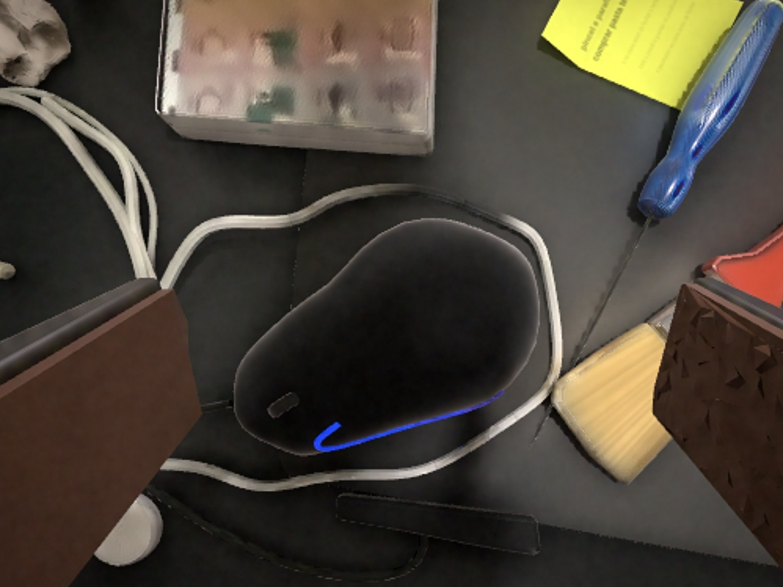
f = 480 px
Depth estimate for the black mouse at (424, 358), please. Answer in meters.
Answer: 0.146 m.
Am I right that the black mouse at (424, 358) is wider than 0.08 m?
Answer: No.
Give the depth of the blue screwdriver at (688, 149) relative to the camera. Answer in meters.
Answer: 0.174 m.
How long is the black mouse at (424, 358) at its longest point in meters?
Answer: 0.108 m.
